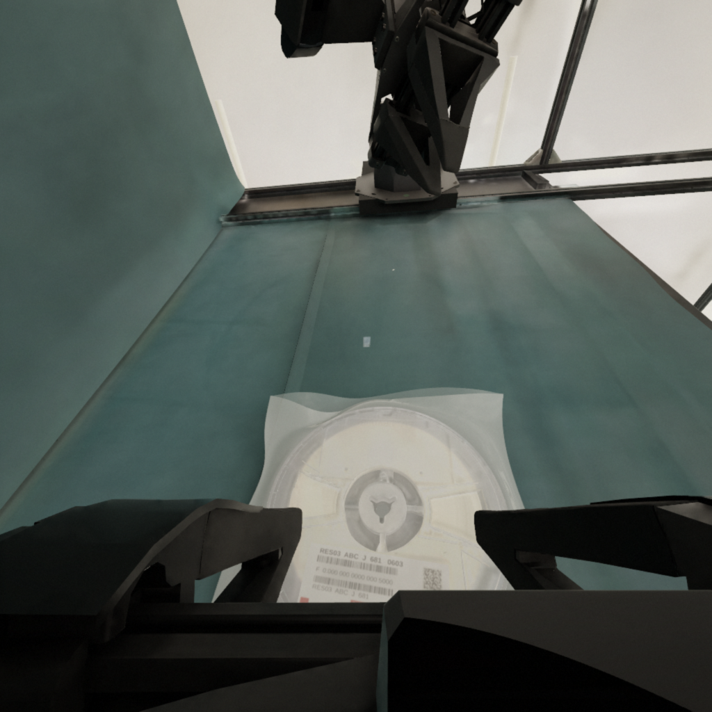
Prompt: how far ahead along the gripper direction is the surface at (419, 320)
No need to be exact.
Response: 11 in

Prompt: How much more must the gripper move forward for its fingers to be level with the surface at (229, 407)? No need to be exact.
Response: 8 in

Prompt: Compute the lateral displacement of the surface at (419, 320) from the center of the fingertips. No need to be exact.
Response: right 3 in

Prompt: gripper cam: up or down to line up with the surface at (419, 320)?
Response: up

Prompt: Along the line the hand is pointing, how far ahead of the fingertips does the surface at (157, 457) lie? No need to be exact.
Response: 7 in

